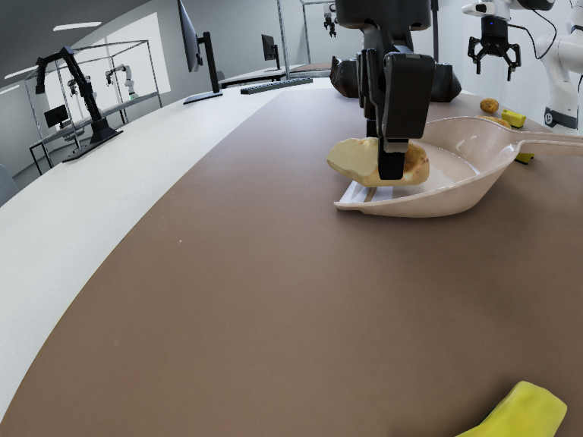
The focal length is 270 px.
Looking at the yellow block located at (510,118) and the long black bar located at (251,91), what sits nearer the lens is the yellow block.
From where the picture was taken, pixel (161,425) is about four inches away.
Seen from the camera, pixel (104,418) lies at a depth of three inches.
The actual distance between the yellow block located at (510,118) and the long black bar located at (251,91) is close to thirty-six inches.
